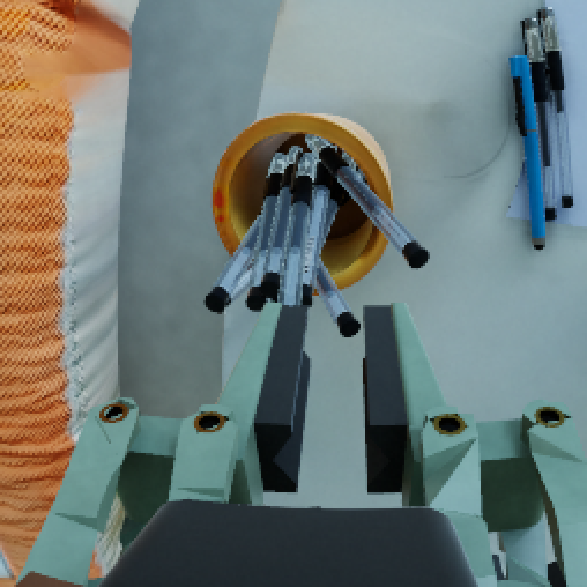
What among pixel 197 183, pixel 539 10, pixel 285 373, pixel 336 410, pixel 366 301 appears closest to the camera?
pixel 285 373

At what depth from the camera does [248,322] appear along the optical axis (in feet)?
1.353

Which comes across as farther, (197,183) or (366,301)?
(197,183)

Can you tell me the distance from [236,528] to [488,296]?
377 millimetres

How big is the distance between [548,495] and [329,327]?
33.5 centimetres

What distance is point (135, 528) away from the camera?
101 mm

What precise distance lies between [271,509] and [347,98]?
1.114ft

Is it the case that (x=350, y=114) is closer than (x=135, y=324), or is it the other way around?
(x=350, y=114)

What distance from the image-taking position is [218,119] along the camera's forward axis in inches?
31.98

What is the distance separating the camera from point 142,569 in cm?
2.7

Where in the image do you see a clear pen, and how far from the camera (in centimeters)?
(541, 91), 30.2 centimeters

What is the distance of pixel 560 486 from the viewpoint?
70mm

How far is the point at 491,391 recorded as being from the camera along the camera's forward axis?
0.407m

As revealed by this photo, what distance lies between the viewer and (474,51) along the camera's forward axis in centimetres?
31.0

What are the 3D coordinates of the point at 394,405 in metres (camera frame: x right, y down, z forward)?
(0.020, 0.023, 0.101)

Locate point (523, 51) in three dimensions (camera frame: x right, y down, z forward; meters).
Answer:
(0.163, -0.170, 0.304)

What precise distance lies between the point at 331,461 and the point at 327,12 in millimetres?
380

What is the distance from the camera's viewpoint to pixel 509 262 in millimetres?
363
